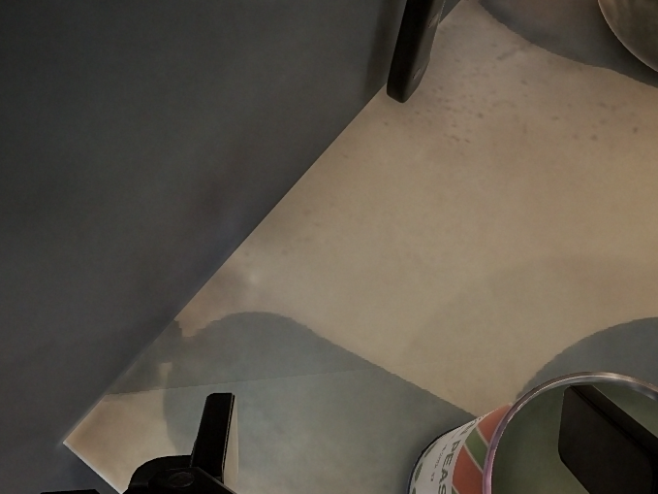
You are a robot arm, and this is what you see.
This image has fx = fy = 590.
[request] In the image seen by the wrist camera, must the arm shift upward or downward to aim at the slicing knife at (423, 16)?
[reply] up
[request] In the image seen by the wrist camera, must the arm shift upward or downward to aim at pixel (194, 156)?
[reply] up
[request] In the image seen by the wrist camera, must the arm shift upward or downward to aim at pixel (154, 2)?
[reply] up
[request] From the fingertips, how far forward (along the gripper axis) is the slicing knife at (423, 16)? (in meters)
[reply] about 0.130 metres
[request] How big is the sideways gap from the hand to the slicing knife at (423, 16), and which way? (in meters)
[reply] right: 0.035 metres
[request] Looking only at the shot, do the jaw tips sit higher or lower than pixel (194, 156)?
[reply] lower
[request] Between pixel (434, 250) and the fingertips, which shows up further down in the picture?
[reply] the fingertips
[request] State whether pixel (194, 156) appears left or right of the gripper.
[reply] left
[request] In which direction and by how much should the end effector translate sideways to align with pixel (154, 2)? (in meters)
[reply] left: 0.063 metres
